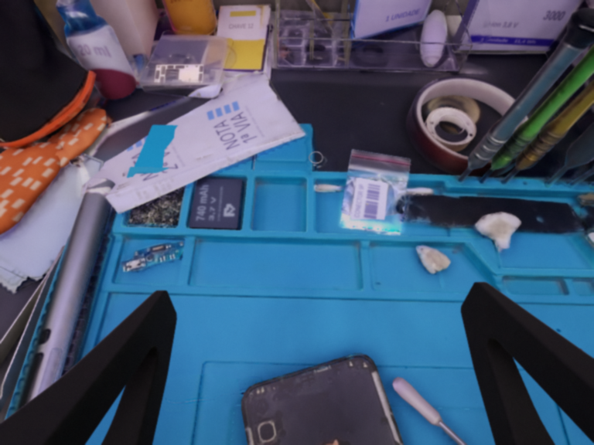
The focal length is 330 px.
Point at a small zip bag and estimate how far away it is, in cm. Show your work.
Pixel: (378, 173)
Edges: (370, 219), (381, 153)
Size in pixels = sqrt((381 - 370)^2 + (219 - 153)^2) = 67 px
Actual size: about 4.6 cm
Depth = focal length * actual size / size in pixels = 330 * 4.6 / 67 = 22.7 cm
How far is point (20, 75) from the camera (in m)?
0.21
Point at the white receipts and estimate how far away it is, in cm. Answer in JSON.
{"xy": [213, 137], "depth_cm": 24.3}
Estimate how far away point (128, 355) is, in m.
0.07
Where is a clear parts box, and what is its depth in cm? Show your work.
Pixel: (203, 56)
Edges: (149, 60), (224, 69)
Size in pixels = sqrt((224 - 149)^2 + (69 - 60)^2) = 76 px
Actual size: about 6.5 cm
Depth = focal length * actual size / size in pixels = 330 * 6.5 / 76 = 28.2 cm
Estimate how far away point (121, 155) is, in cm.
24.5
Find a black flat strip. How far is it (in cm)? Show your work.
Pixel: (546, 220)
Edges: (404, 205), (579, 219)
Size in pixels = sqrt((579 - 404)^2 + (219 - 205)^2) = 176 px
Actual size: about 11.8 cm
Depth = focal length * actual size / size in pixels = 330 * 11.8 / 176 = 22.1 cm
